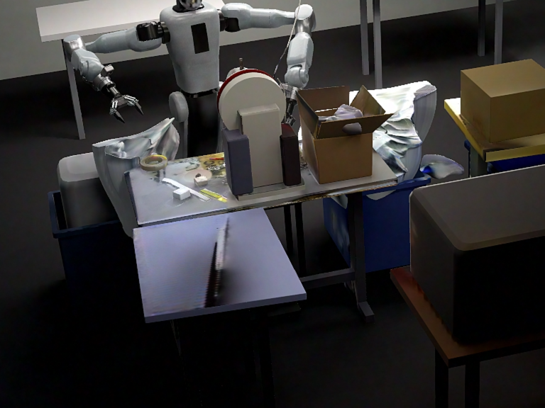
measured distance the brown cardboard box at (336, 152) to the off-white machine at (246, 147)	0.37 meters
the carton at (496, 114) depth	4.60 meters
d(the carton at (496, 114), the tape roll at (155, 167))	1.45 meters
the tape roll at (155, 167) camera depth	4.66 meters
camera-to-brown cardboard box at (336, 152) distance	4.39 meters
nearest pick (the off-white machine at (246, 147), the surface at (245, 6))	The off-white machine at (246, 147)
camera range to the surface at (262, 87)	4.29 meters
